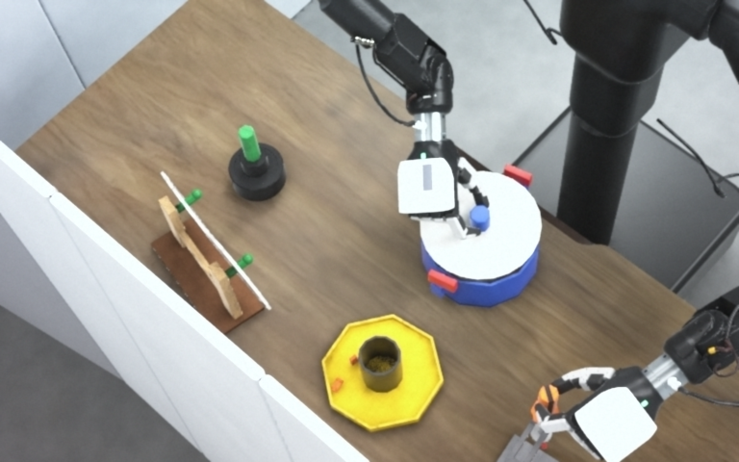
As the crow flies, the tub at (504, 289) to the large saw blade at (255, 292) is 39 cm.
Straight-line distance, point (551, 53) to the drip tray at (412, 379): 142 cm.
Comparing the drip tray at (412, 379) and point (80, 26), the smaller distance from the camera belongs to the drip tray at (412, 379).
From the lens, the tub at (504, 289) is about 188 cm away.
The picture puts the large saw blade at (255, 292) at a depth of 180 cm.
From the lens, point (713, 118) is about 294 cm away.
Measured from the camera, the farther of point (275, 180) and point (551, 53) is point (551, 53).
